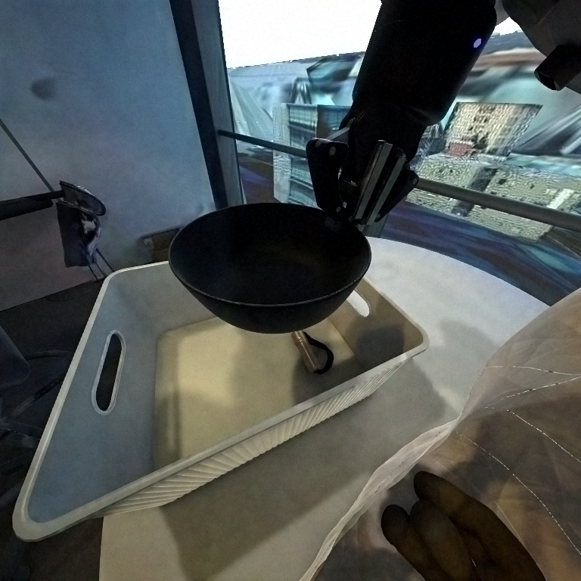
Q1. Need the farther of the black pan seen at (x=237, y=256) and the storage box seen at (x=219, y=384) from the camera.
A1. storage box

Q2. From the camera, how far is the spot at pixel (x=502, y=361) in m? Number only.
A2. 0.134

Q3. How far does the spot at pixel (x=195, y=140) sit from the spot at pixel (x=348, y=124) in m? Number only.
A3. 1.897

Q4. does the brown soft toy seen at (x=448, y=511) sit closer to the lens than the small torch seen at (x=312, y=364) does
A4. yep

